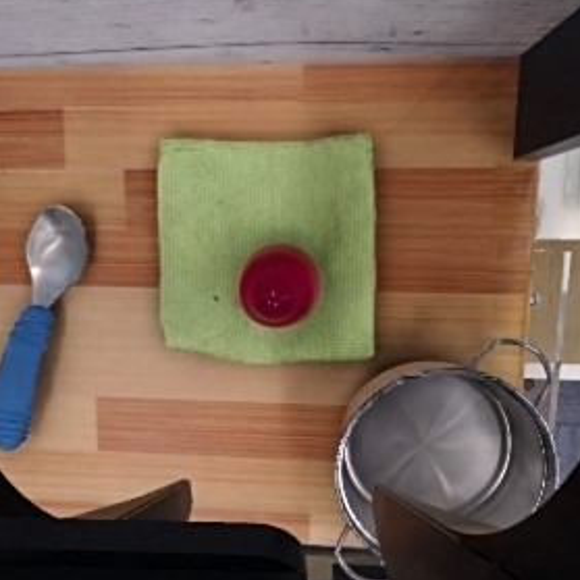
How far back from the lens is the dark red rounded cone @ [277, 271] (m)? around 0.176m
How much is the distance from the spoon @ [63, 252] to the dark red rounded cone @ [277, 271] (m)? around 0.122m
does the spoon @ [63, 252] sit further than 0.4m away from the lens no
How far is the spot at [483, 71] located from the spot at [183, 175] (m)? around 0.150m
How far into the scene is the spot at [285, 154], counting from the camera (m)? around 0.206m
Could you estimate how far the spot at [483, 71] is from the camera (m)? around 0.209m
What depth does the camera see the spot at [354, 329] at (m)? around 0.212m
